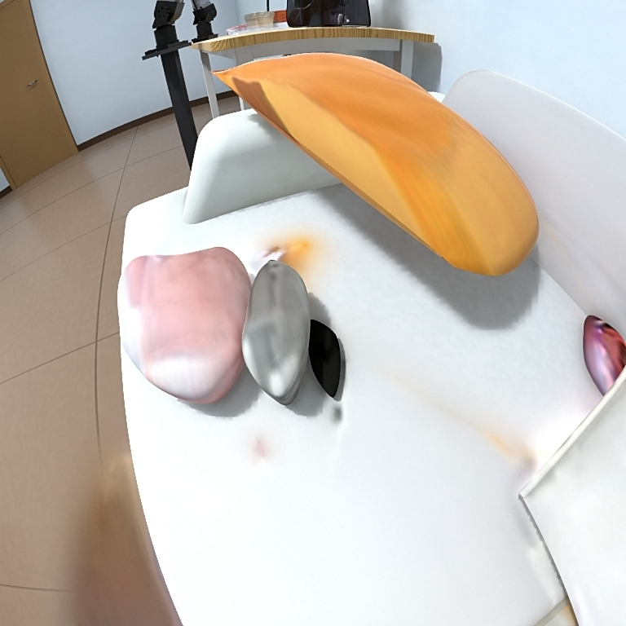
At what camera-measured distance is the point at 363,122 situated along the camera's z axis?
33.1 cm

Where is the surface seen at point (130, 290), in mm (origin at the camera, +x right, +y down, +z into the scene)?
(-227, -28, 341)

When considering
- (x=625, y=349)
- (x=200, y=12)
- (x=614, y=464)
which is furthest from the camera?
(x=200, y=12)

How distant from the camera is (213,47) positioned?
46.1 cm

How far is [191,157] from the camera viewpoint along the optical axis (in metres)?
0.880

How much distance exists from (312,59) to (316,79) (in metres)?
0.094

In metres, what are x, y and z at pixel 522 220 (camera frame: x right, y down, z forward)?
(0.252, -0.111, 0.305)

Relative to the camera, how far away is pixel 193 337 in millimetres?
301

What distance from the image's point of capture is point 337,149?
0.336 m

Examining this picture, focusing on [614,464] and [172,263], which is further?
[172,263]

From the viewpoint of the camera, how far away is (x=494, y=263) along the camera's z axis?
28.6cm

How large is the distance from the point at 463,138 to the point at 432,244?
0.577 feet

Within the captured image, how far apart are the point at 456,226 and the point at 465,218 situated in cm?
1.4

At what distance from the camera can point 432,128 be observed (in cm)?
33.1

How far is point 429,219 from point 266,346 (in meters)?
0.210

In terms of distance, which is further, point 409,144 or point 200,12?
point 200,12

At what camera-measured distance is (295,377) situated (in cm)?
28.6

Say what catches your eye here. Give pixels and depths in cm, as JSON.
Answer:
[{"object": "orange cushion", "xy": [446, 172], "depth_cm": 30.1}]
